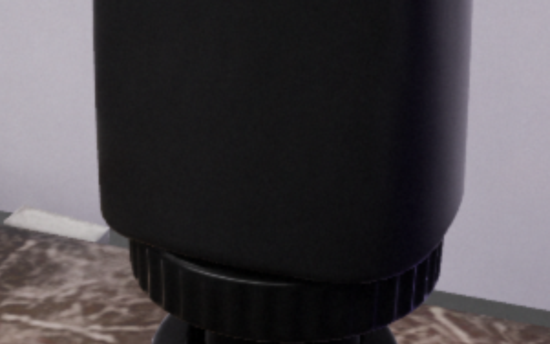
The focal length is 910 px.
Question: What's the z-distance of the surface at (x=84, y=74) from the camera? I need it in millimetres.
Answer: 410

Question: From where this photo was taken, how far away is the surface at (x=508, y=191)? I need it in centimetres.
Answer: 36.7

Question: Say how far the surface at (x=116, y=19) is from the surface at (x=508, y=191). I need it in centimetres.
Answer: 33.1

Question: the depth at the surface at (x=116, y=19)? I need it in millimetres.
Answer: 52

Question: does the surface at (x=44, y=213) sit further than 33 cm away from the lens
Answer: Yep

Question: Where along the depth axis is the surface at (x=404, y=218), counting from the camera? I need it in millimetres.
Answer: 51

